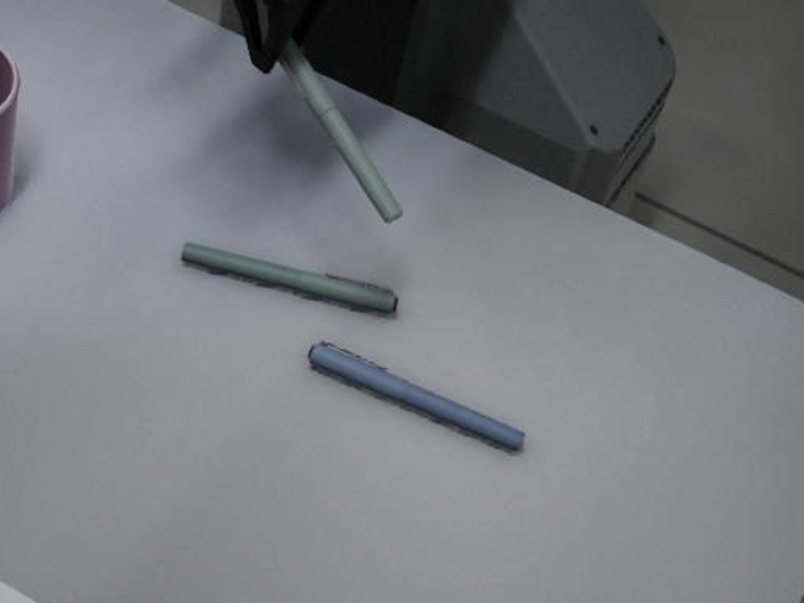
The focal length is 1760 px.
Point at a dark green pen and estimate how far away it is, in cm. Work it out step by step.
Position in the image: (193, 252)
Edge pixels: (182, 251), (299, 280)
Size in the image = √((299 − 182)² + (280 − 251)²) = 121 px
Real size ≈ 7.6 cm
Distance = focal length × real size / size in the image = 1760 × 7.6 / 121 = 110.5 cm
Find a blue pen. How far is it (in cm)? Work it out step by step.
Position in the image: (494, 429)
Edge pixels: (403, 391), (521, 442)
Size in the image = √((521 − 403)² + (442 − 391)²) = 129 px
Real size ≈ 7.7 cm
Distance = focal length × real size / size in the image = 1760 × 7.7 / 129 = 105.1 cm
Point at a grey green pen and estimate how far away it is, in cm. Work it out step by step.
Position in the image: (336, 129)
Edge pixels: (326, 111), (396, 220)
Size in the image = √((396 − 326)² + (220 − 111)²) = 130 px
Real size ≈ 7.9 cm
Distance = focal length × real size / size in the image = 1760 × 7.9 / 130 = 107.0 cm
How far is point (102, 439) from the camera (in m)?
1.02
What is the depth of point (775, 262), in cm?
225.5
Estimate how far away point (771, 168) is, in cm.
236.8
